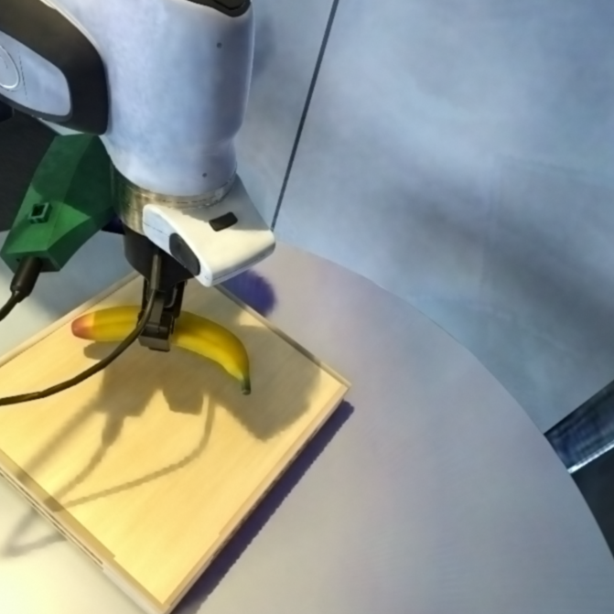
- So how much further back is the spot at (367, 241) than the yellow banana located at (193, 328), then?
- 0.935 metres
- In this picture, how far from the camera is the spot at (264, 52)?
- 1.319 metres
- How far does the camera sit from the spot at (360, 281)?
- 0.807 metres
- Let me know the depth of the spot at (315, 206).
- 1.508 metres
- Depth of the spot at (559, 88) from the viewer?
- 1.026 metres
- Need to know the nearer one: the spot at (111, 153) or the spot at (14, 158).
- the spot at (111, 153)
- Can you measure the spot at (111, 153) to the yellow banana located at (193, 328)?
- 0.215 metres
